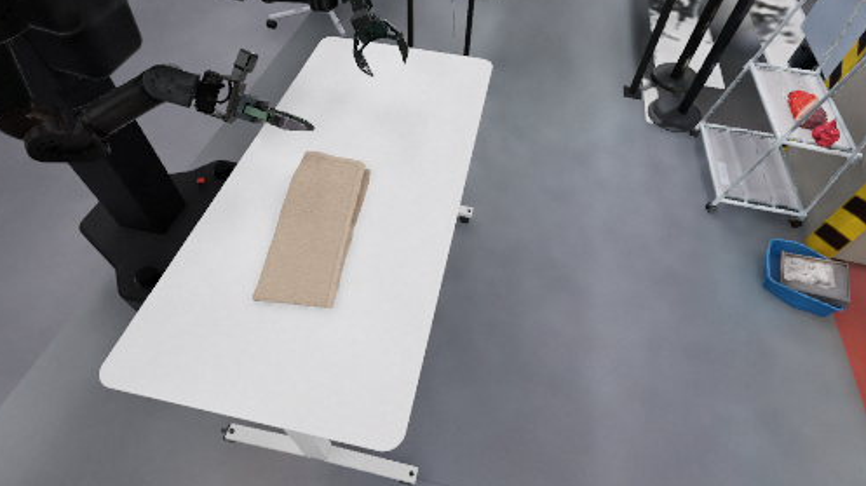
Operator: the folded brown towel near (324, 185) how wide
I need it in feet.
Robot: 0.6 feet
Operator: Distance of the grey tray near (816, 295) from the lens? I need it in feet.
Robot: 6.2 feet
